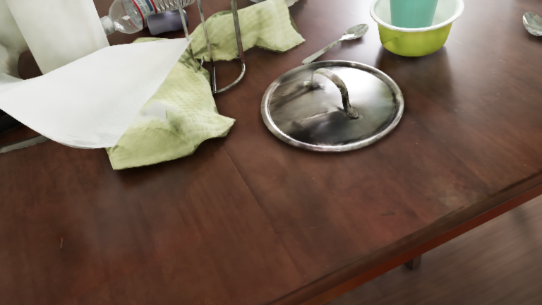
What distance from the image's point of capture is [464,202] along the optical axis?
55.5 cm

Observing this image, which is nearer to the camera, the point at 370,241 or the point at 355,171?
the point at 370,241

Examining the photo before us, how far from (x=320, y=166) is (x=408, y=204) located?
4.50 inches

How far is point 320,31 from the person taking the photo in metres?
0.844

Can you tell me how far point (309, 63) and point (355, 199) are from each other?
0.279 m

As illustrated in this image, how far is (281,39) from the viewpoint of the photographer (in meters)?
0.809

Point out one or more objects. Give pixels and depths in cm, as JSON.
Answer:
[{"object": "wire utensil", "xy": [240, 47], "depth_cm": 77.1}, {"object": "silver pot lid", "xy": [319, 104], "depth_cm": 68.7}, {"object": "teaspoon", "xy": [362, 28], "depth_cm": 82.7}, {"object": "silver spoon", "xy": [533, 21], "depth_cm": 78.2}, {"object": "small rounded block", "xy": [165, 18], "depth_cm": 87.4}]

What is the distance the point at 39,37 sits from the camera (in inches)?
30.18

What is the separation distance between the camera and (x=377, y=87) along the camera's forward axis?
70.9 cm

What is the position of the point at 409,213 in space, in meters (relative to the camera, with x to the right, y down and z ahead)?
(0.151, 0.066, 0.552)

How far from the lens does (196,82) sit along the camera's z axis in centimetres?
74.1

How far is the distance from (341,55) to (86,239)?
45.6cm

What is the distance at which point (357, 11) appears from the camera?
0.877 m

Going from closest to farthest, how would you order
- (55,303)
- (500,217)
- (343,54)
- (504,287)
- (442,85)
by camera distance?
(55,303)
(442,85)
(343,54)
(504,287)
(500,217)

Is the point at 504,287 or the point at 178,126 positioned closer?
the point at 178,126

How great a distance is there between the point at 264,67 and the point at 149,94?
0.225 meters

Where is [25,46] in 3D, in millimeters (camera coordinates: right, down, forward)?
(-428, -184, 885)

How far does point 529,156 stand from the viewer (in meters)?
0.593
